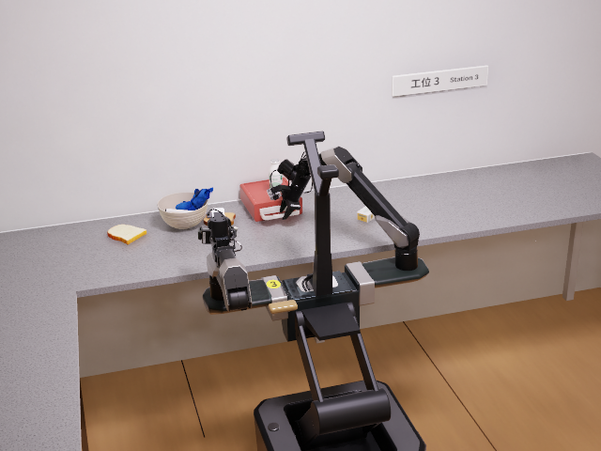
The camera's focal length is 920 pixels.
Along the camera's viewing axis, the blue cloth at [192, 204] is 3.55 meters out.
The distance between the lens and point [88, 326] is 3.83 meters.
Of the two, point [128, 74] and point [393, 316], the one nearest the camera is point [128, 74].
The camera sees point [94, 364] at a depth of 3.91 meters.
The estimated depth of point [239, 6] from the camera is 3.42 meters.
From the lens, point [360, 178] is about 3.24 meters away.
The segment joining the blue cloth at [192, 204] and point [128, 74] has a length of 0.54 meters.
